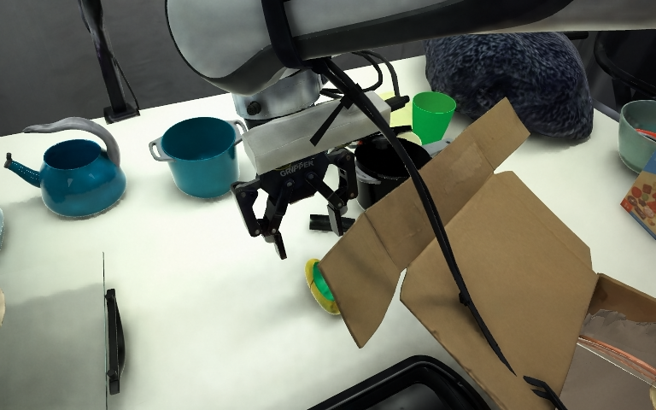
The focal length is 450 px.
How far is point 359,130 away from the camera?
0.402 m

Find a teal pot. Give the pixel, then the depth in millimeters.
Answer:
[207,140], 771 millimeters

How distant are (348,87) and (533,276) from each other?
0.294 meters

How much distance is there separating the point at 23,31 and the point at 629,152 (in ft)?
3.936

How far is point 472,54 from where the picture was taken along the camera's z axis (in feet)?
2.597

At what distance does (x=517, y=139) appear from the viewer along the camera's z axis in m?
0.569

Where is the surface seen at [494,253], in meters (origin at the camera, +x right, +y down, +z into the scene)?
(0.163, 0.047, 0.442)

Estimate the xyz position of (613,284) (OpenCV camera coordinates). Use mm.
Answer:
(314, 87, 498)

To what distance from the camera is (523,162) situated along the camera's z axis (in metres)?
0.832

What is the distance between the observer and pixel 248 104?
0.426 metres

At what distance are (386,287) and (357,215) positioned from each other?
0.389 metres

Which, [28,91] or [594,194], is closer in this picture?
[594,194]

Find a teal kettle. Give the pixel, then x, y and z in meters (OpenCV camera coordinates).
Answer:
(75, 170), at (-0.361, -0.050, 0.648)

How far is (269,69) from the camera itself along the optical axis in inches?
11.01

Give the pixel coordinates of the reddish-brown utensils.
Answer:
(631, 365)

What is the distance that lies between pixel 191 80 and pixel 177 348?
2.714ft

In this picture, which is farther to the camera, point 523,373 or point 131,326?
point 131,326

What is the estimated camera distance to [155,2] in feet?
3.338

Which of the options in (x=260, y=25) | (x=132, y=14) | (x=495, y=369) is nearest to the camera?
(x=260, y=25)

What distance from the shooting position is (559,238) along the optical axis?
511 mm
